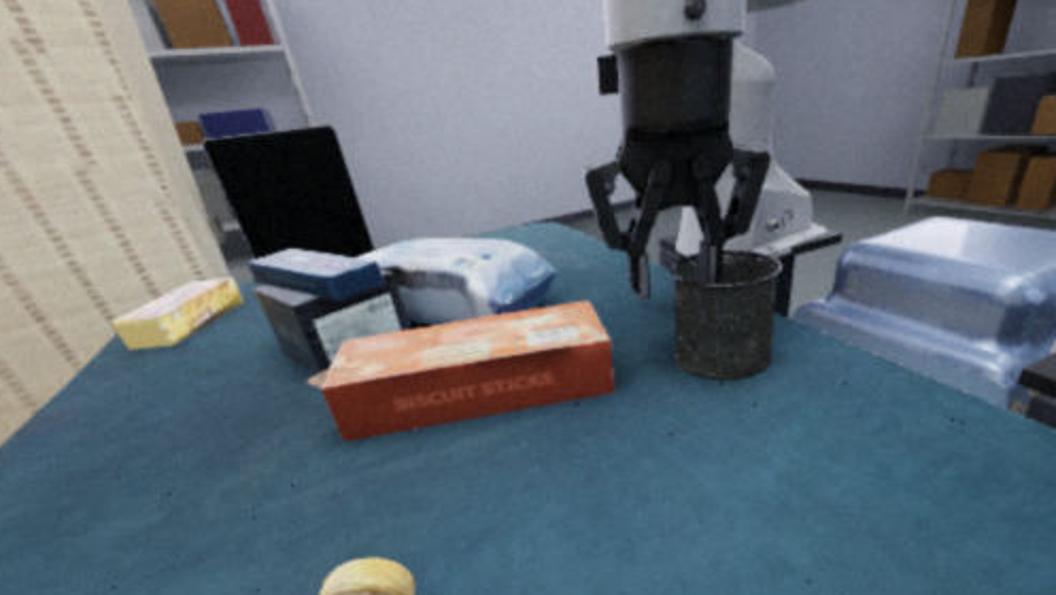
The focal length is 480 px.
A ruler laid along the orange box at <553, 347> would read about 21.9 cm.
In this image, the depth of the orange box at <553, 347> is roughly 36.9 cm.
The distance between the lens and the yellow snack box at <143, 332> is 57.8 cm.
